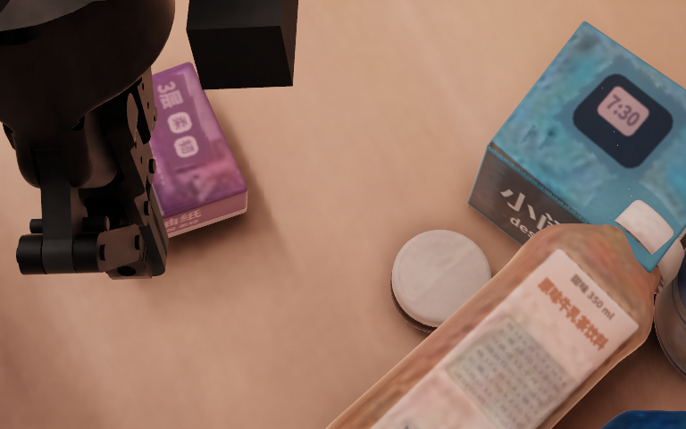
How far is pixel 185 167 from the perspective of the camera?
76.0 cm

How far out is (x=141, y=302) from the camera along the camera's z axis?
0.771m

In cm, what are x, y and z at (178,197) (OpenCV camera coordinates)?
(-6.8, -0.7, 75.6)

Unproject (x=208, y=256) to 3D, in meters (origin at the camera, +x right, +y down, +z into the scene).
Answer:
(-0.057, 0.018, 0.780)

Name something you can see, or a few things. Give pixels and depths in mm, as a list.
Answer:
- light brown drink bottle (589, 305): 709 mm
- blue box (571, 147): 742 mm

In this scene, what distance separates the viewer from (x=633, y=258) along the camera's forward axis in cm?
72.5

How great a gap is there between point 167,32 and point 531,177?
9.48 inches

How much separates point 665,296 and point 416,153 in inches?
5.00

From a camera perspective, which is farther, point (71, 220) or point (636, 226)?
point (636, 226)

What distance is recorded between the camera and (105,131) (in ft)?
1.830

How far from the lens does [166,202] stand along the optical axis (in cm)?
75.5

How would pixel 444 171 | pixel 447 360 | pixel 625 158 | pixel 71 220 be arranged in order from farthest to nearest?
pixel 444 171, pixel 625 158, pixel 447 360, pixel 71 220

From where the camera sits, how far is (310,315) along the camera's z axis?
0.774 metres

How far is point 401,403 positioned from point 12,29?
261mm

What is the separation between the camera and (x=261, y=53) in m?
0.485

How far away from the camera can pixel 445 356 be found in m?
0.696

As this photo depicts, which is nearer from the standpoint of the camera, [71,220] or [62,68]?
[62,68]

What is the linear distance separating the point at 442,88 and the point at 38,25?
349 mm
